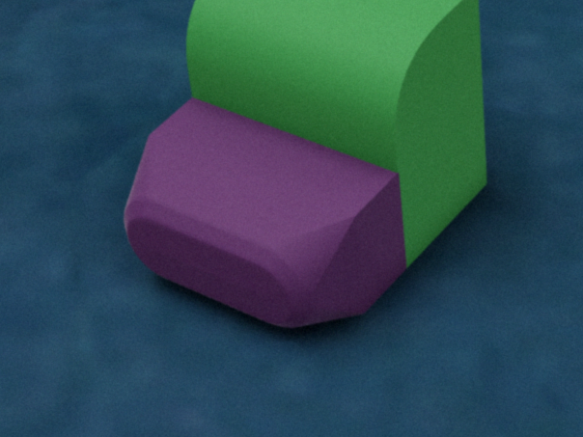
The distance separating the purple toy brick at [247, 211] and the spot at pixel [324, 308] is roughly 1.2 in.
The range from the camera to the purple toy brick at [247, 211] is 18.7 in.
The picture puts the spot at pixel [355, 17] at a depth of 18.8 in.
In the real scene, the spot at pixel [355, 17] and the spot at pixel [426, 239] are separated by 2.5 in, point to point.
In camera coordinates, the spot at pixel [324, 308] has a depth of 18.7 in.
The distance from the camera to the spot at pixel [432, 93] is 18.9 in.
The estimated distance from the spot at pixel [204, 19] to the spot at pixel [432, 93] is 2.4 in.
